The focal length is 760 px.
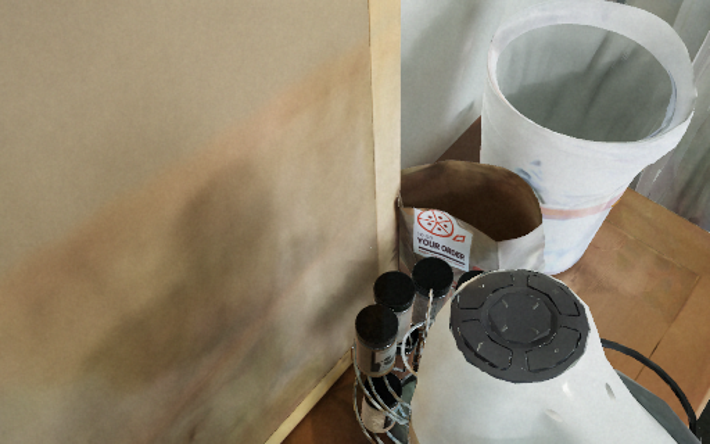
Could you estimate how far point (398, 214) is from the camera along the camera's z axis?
2.876 ft

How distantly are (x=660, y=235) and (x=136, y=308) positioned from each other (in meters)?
0.83

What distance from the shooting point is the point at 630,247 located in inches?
44.00

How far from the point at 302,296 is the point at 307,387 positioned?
186 mm

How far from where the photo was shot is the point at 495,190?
88.2 cm

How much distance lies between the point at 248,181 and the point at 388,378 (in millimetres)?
376

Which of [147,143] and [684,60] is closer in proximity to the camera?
[147,143]

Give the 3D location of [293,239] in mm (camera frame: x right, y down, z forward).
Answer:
(-57, 16, 707)

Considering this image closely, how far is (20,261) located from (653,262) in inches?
35.70

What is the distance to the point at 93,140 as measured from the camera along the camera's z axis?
45.0 cm

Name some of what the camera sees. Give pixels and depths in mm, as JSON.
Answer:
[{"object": "wire spice rack", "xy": [408, 386], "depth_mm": 981}, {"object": "spice jar", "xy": [379, 337], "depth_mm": 774}]

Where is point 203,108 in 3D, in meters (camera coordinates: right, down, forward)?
(-0.102, -0.076, 0.514)

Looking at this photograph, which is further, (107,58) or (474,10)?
(474,10)

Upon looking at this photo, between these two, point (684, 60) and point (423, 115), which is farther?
point (423, 115)

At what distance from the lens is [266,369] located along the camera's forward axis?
2.642 ft

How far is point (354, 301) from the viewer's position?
906mm

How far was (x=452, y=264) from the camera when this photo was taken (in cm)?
87.9

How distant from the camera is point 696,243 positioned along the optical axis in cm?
112.3
